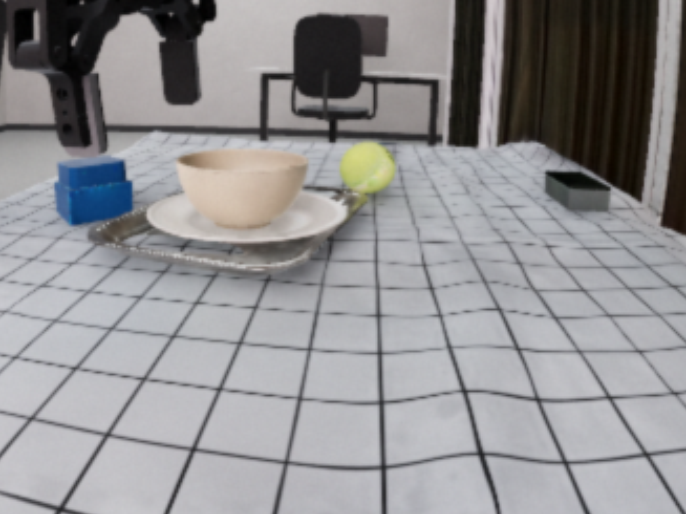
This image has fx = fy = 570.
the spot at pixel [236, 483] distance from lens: 20.6 centimeters
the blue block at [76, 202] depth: 49.5 centimeters
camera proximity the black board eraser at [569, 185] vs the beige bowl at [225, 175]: the beige bowl
